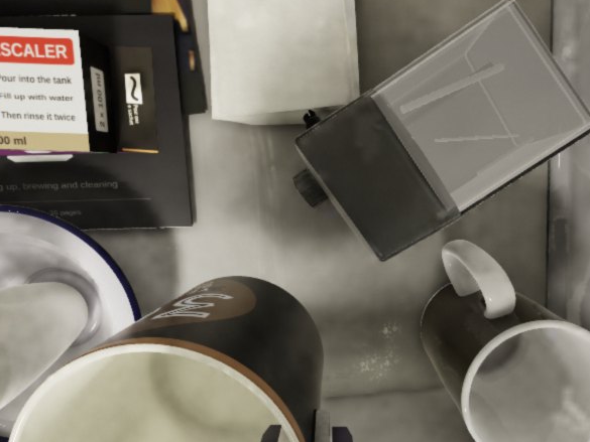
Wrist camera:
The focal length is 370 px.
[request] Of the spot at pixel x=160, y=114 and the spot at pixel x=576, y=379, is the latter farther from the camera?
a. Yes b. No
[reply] b. No
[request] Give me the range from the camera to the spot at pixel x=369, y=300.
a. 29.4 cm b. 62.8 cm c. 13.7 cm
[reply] a. 29.4 cm
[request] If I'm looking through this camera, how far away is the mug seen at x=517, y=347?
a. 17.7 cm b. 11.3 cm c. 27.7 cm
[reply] c. 27.7 cm
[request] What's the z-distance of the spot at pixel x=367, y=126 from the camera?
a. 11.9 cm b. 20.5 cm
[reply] b. 20.5 cm
